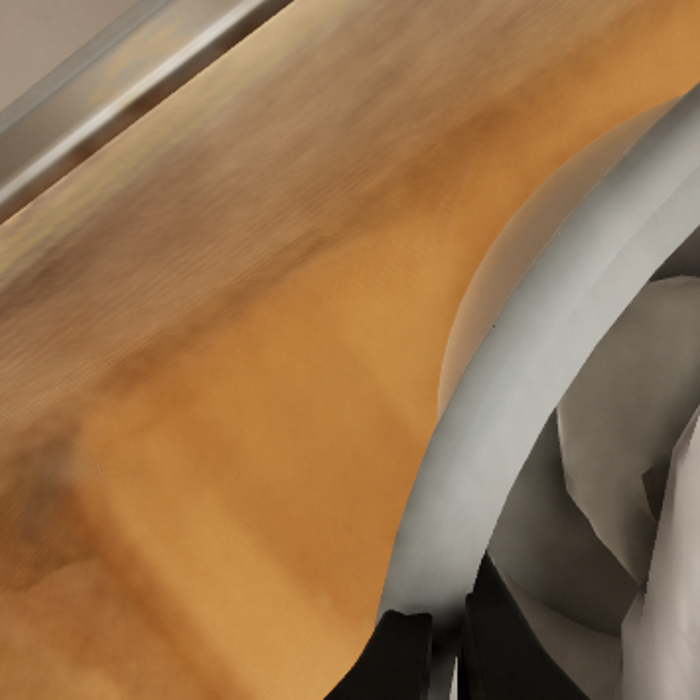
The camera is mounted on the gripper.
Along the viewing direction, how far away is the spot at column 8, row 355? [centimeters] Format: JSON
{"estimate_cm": 16.6}
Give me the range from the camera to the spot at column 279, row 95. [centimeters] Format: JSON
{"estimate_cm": 11.1}
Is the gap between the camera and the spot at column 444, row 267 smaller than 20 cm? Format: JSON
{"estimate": false}
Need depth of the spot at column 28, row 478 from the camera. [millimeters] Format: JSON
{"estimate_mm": 280}
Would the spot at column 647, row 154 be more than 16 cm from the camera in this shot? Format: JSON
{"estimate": false}
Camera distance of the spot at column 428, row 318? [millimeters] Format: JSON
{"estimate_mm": 245}
